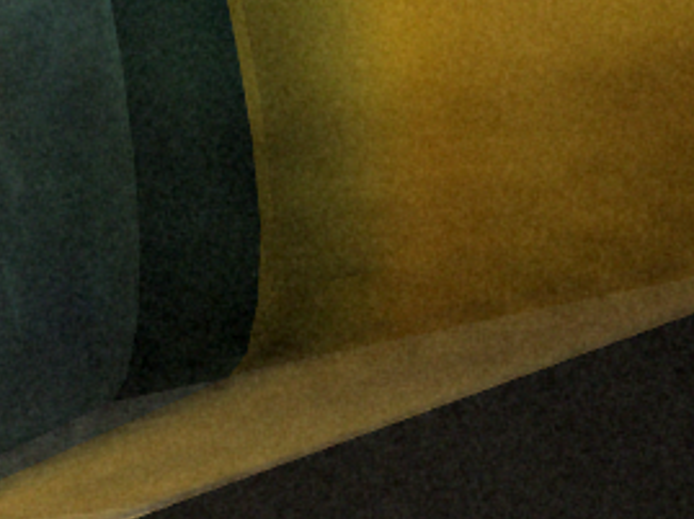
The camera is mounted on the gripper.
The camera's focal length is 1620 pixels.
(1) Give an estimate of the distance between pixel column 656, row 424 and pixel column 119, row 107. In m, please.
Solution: About 0.24m
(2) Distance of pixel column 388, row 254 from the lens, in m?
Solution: About 0.04m
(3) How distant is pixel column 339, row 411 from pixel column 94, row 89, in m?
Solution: About 0.03m
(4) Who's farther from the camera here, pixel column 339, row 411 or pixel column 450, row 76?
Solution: Pixel column 339, row 411
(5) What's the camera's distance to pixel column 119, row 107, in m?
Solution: About 0.04m
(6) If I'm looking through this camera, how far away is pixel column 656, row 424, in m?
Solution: About 0.27m
